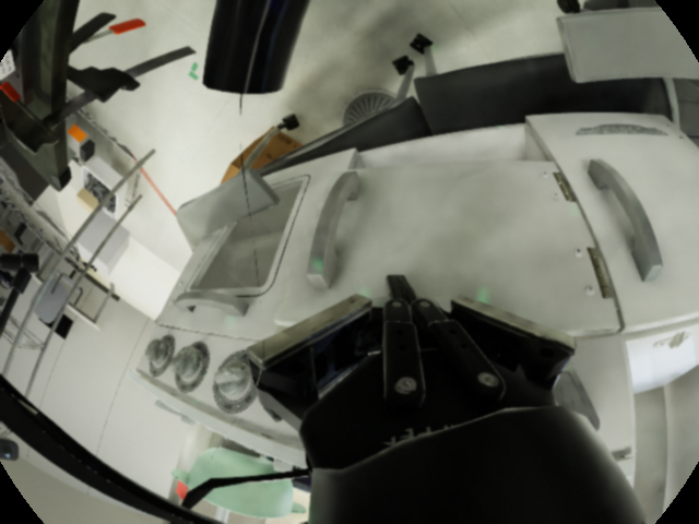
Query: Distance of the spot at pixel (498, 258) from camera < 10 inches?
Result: Yep.
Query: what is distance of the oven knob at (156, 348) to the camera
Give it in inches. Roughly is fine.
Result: About 10 inches.
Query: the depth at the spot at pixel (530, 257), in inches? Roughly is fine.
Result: About 6 inches.
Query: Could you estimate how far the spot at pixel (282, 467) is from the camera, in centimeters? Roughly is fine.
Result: About 21 centimeters.
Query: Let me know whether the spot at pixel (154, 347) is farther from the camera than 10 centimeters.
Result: Yep.
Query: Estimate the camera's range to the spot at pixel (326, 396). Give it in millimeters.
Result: About 75 millimeters.
